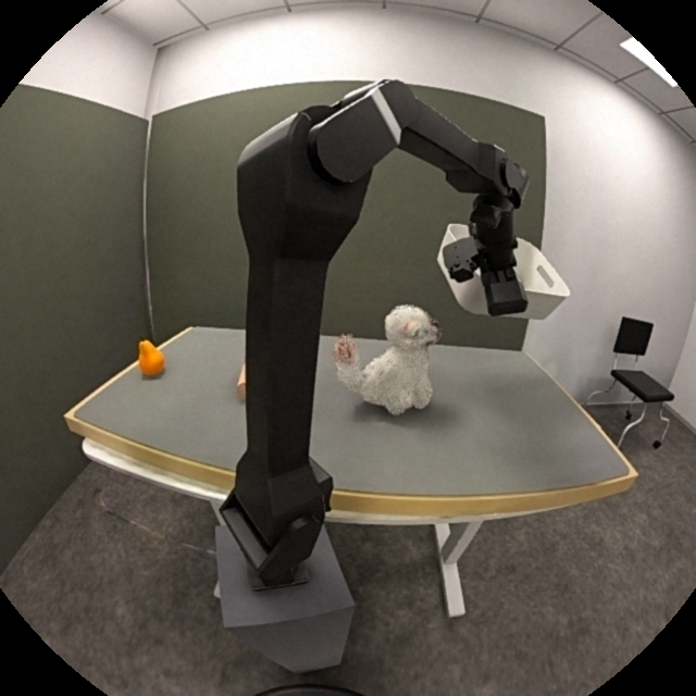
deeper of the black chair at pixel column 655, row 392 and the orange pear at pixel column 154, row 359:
black chair
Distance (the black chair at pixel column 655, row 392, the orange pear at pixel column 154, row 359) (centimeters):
259.1
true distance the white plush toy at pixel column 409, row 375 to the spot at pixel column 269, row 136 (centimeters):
44.1
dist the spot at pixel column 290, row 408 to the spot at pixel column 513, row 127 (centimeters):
183.3
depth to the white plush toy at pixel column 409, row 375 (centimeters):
50.3
